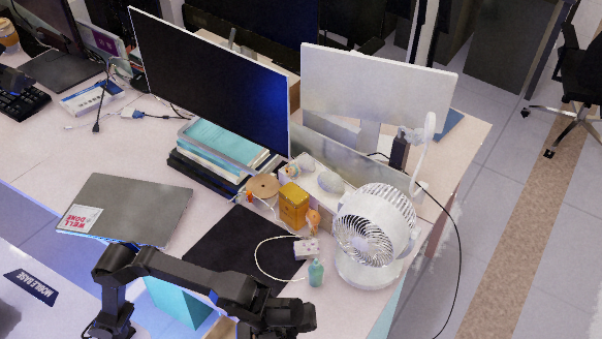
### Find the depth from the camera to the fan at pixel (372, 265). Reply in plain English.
The depth is 135 cm.

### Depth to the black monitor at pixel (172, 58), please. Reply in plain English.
It's 154 cm away.

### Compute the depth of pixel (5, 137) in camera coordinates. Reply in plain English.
The depth is 183 cm.

